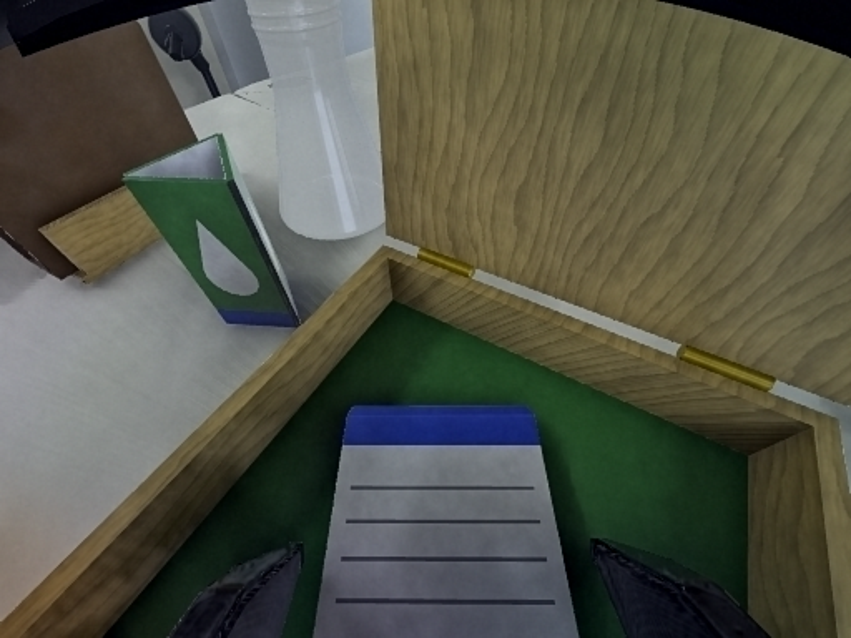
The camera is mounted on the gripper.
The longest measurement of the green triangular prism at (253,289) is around 3.6 in.
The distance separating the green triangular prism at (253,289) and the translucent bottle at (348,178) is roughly 3.8 in.
